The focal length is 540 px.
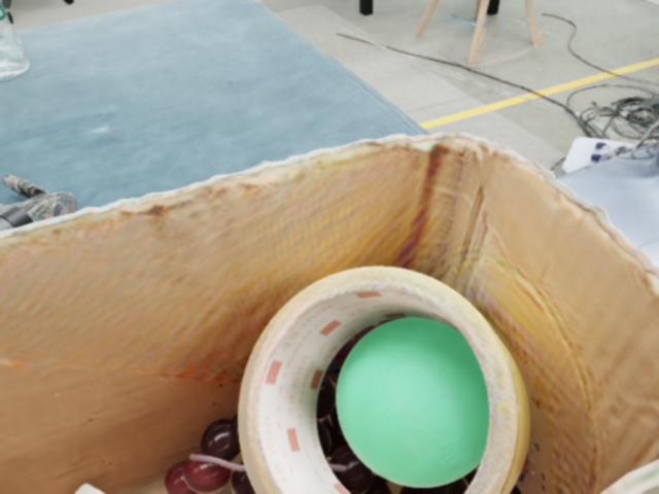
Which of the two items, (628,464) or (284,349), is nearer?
(628,464)

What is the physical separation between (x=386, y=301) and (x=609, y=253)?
7.2 cm

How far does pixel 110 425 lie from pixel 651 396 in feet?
0.624

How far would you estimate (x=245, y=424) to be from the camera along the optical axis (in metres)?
0.180

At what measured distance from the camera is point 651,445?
0.481ft

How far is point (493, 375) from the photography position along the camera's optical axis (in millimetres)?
155

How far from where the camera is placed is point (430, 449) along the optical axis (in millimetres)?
184

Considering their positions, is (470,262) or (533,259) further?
(470,262)

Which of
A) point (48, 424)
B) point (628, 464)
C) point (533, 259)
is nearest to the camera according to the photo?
point (628, 464)

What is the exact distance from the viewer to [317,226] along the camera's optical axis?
200 mm

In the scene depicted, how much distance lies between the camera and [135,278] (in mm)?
180

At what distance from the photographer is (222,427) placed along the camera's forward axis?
0.237m

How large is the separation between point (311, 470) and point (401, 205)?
104 mm

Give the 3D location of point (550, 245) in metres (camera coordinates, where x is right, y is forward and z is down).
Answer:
(0.070, 0.172, 0.000)

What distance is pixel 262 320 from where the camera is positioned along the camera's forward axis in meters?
0.215

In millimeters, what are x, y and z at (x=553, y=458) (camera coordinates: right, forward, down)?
(79, 191, 74)

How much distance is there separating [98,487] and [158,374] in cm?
7.4
